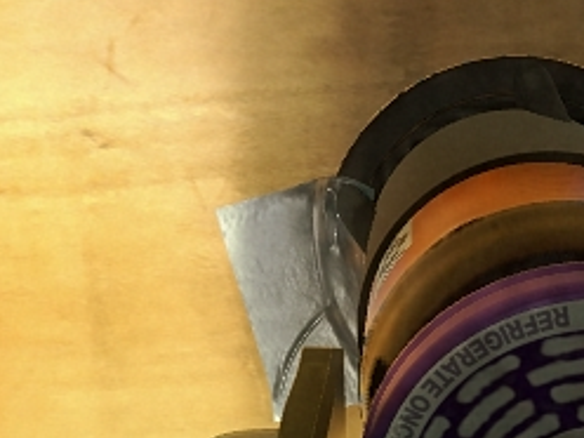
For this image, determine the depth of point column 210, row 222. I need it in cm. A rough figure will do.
about 26 centimeters
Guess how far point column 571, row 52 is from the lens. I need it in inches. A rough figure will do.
about 9 inches
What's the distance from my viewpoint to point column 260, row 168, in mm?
about 256 millimeters
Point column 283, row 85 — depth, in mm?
about 249 millimeters
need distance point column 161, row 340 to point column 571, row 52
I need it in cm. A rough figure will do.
about 15 centimeters
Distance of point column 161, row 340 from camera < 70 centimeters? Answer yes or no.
yes
